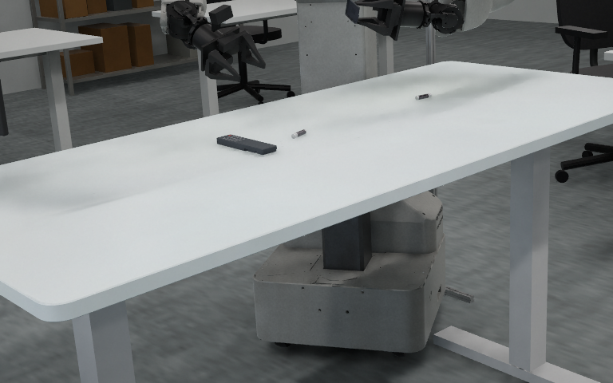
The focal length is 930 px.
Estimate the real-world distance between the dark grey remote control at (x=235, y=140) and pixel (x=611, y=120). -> They're about 0.79 m apart.
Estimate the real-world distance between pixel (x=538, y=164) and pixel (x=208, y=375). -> They're about 1.09 m apart.
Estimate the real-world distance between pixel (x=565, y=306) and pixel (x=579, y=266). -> They're about 0.34 m apart.
